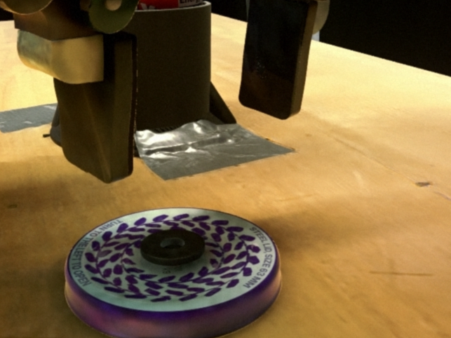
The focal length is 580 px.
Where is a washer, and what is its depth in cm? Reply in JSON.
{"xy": [182, 238], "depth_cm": 18.0}
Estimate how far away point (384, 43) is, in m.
0.914
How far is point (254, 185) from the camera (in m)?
0.247
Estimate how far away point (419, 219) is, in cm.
21.2
